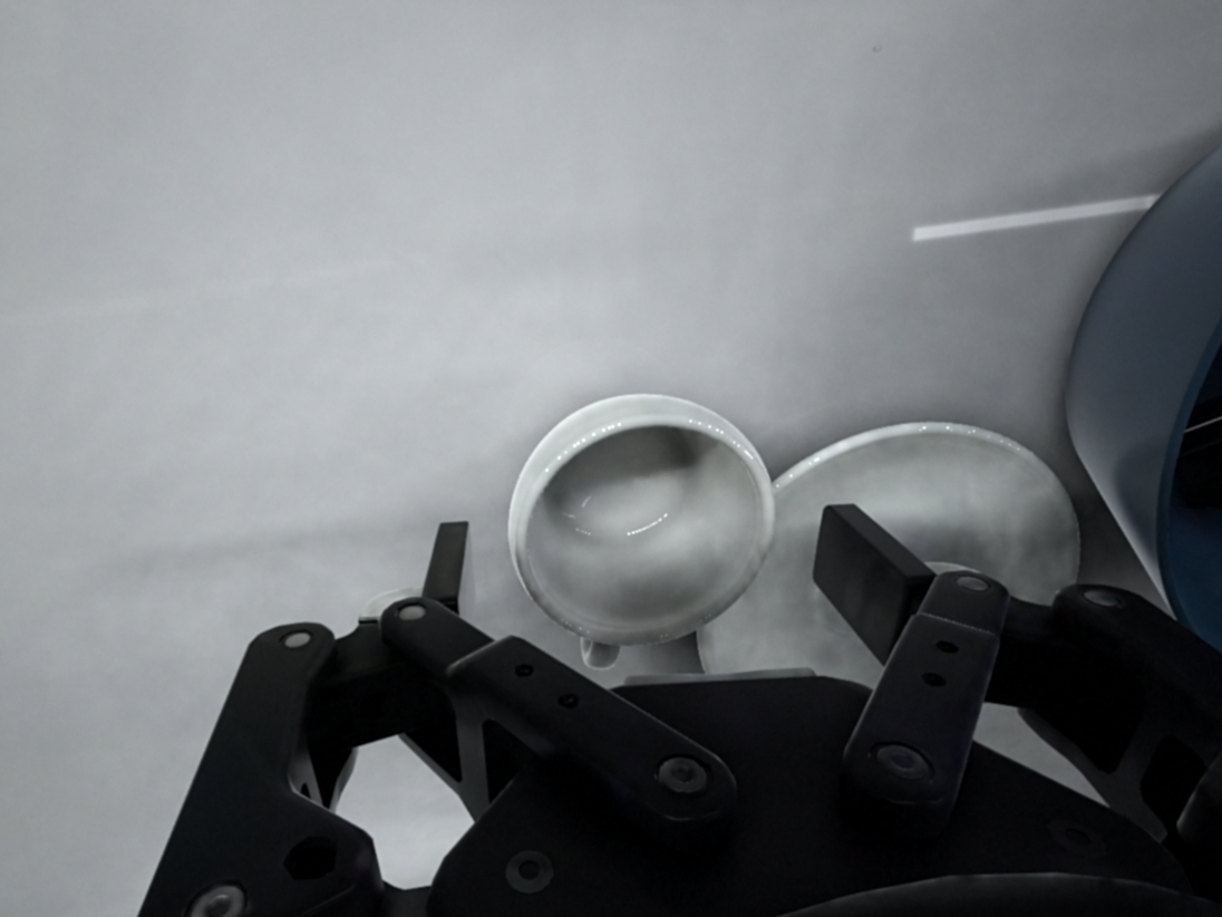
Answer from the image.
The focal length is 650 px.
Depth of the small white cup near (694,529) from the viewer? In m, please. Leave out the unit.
0.189
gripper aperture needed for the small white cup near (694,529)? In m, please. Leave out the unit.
0.062
